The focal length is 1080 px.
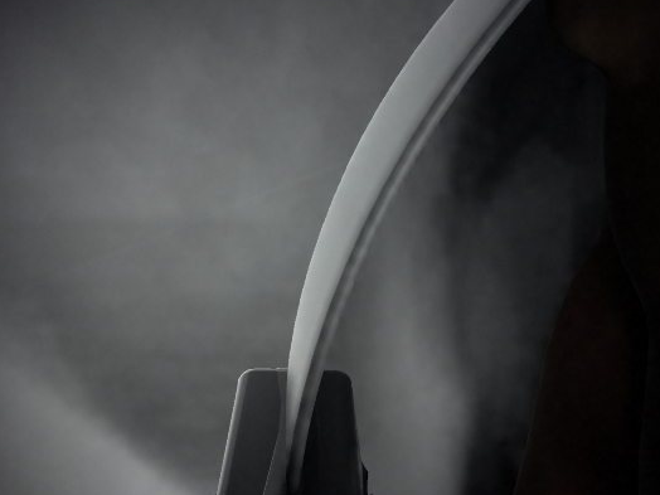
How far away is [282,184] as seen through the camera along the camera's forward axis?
8.56 inches

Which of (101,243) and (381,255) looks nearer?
(381,255)

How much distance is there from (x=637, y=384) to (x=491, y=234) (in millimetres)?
35

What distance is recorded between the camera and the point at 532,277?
0.17 m

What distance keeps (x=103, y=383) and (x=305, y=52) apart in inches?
3.12

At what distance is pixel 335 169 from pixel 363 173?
109 mm

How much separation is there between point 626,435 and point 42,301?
119mm

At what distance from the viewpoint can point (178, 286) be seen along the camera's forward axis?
220mm

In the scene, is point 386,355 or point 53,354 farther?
point 53,354

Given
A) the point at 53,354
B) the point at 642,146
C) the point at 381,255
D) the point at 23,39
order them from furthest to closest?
the point at 53,354 → the point at 23,39 → the point at 381,255 → the point at 642,146

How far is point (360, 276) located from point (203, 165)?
0.07m

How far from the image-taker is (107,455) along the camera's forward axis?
0.750 feet

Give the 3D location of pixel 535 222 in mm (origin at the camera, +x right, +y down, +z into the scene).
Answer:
(32, -4, 170)

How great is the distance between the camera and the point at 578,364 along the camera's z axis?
151 mm

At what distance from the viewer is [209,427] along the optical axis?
23.2cm

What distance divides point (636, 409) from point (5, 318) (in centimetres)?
12.6

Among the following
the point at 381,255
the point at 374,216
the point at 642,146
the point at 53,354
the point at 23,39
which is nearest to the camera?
the point at 374,216

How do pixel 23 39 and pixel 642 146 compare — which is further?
pixel 23 39

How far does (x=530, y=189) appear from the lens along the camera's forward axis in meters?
0.17

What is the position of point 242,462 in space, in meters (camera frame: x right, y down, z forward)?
(-0.009, 0.022, 0.108)

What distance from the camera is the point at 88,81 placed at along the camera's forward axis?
0.20 meters

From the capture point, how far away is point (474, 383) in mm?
177

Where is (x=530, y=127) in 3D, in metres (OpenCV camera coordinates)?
(0.030, -0.018, 0.164)
